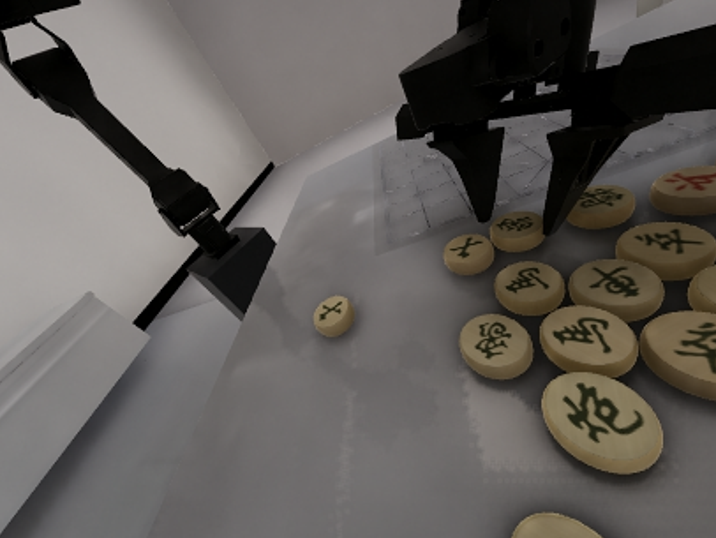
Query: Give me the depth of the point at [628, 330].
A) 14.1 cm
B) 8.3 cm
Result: A
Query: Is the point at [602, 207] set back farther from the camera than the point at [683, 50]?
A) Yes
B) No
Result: A
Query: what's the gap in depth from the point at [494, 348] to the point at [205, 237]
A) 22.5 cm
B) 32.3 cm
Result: B
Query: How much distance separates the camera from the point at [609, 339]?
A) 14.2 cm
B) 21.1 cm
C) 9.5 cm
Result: A
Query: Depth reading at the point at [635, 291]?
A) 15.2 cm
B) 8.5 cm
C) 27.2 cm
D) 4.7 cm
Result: A
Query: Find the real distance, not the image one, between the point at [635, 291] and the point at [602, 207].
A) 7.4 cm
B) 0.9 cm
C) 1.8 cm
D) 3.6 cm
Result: A
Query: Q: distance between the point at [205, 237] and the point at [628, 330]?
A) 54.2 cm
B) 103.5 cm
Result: A
